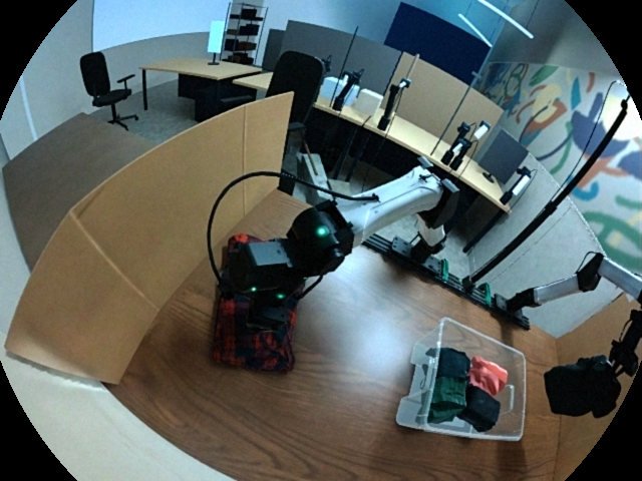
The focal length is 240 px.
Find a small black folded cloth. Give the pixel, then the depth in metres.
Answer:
[487, 415], 0.384 metres

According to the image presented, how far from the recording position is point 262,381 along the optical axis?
0.431 metres

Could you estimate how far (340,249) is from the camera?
31.0cm

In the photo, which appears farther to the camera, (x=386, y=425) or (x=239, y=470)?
(x=386, y=425)

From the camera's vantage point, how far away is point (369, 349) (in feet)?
1.782

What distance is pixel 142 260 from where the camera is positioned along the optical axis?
0.353 meters

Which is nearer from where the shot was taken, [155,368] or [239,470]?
[239,470]

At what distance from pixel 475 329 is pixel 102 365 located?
103.8 centimetres

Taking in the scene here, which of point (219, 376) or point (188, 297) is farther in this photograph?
point (188, 297)

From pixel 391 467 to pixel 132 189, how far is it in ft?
2.479

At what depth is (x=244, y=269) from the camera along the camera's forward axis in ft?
0.930

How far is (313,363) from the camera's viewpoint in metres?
0.488

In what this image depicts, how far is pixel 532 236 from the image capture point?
4.227ft

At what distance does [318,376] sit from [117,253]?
0.472 meters

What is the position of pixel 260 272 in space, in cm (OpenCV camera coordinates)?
(-7.7, 4.0, 29.1)

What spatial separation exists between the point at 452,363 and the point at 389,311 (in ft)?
0.771

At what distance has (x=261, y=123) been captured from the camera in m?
0.523

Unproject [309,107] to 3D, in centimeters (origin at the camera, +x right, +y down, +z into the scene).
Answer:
(-7.6, -87.7, 138.8)
